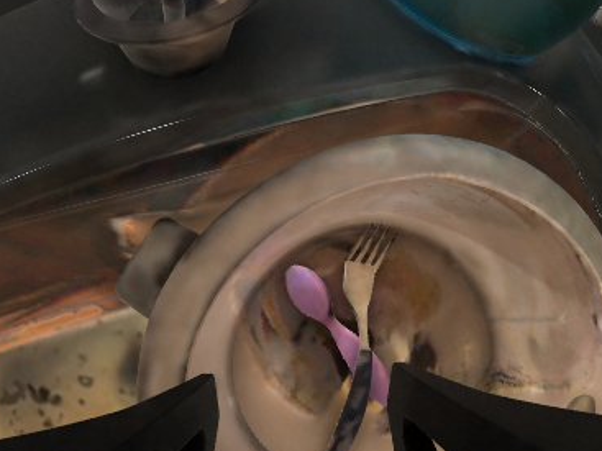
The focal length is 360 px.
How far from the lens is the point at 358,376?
220mm

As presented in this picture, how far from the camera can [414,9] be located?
137 mm

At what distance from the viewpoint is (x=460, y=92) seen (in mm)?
163

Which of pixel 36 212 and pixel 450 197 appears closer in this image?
pixel 36 212

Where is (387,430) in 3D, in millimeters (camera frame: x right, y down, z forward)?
(61, 145, 225)

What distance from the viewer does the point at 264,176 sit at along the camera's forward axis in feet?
0.490

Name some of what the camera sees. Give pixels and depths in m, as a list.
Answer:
- fork (361, 376): 0.220 m
- purple spoon (304, 286): 0.244 m

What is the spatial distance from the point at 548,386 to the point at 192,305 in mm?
200

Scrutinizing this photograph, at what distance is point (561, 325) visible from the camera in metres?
0.160

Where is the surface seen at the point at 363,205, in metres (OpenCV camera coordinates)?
(0.037, -0.012, 0.213)

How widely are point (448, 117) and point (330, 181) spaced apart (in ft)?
0.306

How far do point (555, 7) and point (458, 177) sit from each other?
0.085 m

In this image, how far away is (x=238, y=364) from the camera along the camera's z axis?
0.236 meters

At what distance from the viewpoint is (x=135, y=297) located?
129 mm

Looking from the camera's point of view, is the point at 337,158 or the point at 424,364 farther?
the point at 424,364

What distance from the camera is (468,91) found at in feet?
0.541

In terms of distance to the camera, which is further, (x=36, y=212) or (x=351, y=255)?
(x=351, y=255)

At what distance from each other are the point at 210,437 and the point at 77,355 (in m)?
0.208
